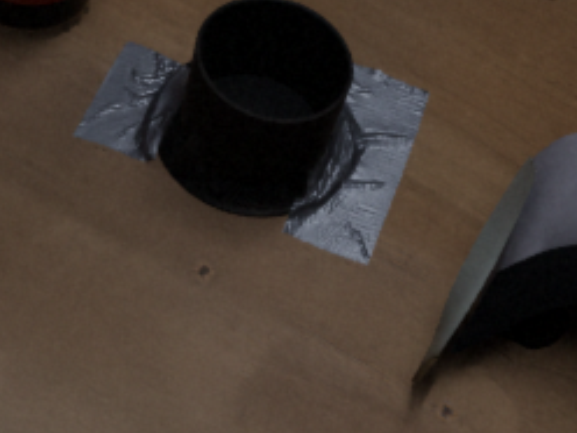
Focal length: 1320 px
From the camera, how far is point (552,1), in cm?

81.1 cm.

Now find how far the black cup holder at pixel (310,150) is from point (80,15). Report lengths in cm.

15.8 cm.

Tell me the distance from the viewpoint to the black cup holder at pixel (310,150). Report lengths in cm.

67.2 cm.

